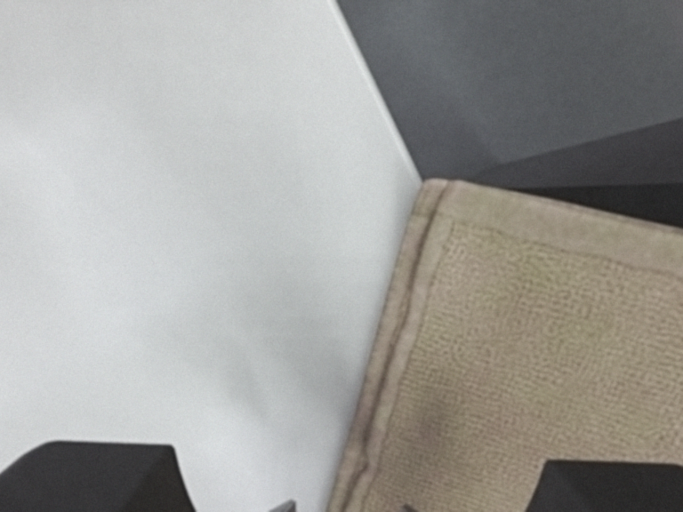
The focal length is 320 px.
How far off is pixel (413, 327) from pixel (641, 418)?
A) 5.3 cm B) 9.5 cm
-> B
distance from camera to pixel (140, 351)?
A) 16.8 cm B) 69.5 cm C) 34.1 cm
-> A
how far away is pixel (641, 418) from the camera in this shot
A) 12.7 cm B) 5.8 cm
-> A
